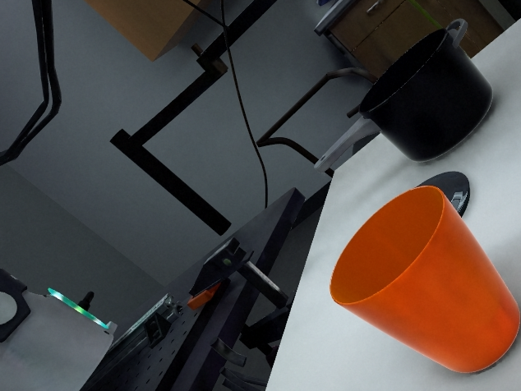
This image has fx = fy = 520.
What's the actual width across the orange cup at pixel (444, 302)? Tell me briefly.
About 65 millimetres, judging by the image.
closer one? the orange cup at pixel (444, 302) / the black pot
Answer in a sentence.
It's the orange cup.
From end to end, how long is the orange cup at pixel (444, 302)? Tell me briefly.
Maybe 99 millimetres.
